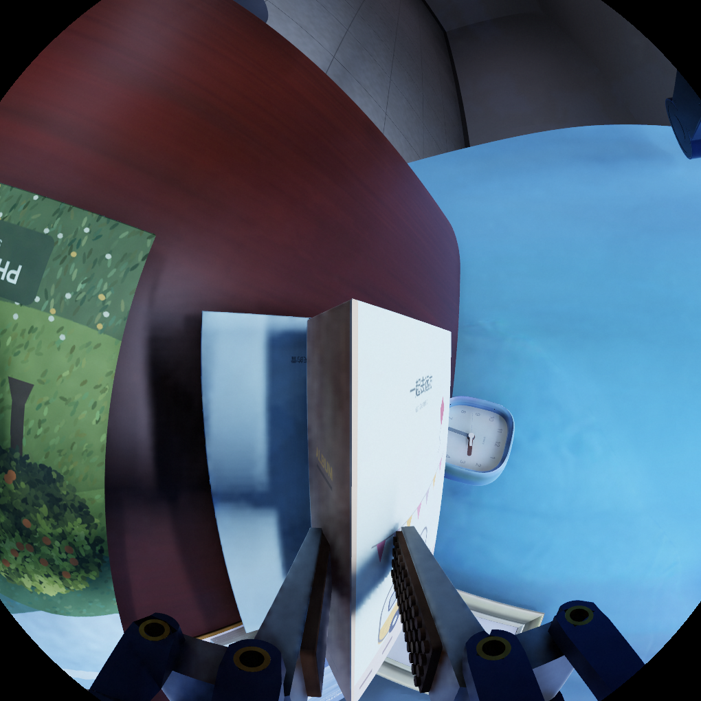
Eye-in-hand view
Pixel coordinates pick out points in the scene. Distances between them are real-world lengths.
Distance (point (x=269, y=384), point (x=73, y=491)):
9 cm.
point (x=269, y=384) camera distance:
13 cm.
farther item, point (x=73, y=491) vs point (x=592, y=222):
Point (x=592, y=222).
